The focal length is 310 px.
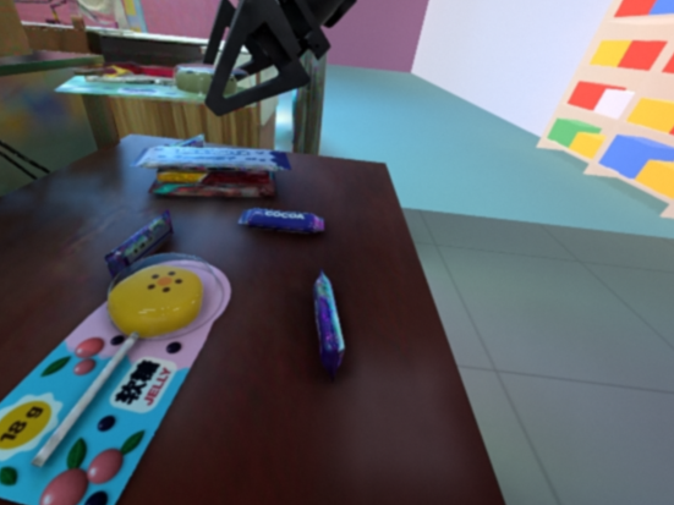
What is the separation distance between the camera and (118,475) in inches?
4.52

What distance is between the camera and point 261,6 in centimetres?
19.5

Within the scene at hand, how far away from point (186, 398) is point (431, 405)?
127 mm

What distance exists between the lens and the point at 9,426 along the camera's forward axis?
120 mm

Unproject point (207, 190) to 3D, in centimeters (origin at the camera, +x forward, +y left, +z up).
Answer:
(31.3, 14.0, 6.7)

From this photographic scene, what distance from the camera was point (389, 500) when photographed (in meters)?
0.130

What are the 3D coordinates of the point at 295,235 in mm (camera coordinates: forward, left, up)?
(285, 41, 16)

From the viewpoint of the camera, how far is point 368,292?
0.235 meters

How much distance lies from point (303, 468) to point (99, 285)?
7.02 inches

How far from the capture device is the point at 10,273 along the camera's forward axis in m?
0.190

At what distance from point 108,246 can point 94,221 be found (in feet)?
0.152

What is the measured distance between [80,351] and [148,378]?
4.5 centimetres

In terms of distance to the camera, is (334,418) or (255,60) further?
(255,60)

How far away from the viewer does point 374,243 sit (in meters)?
0.293

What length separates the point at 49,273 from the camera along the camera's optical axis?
196mm

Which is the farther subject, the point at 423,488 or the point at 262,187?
the point at 262,187

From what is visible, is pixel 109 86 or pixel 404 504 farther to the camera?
pixel 109 86
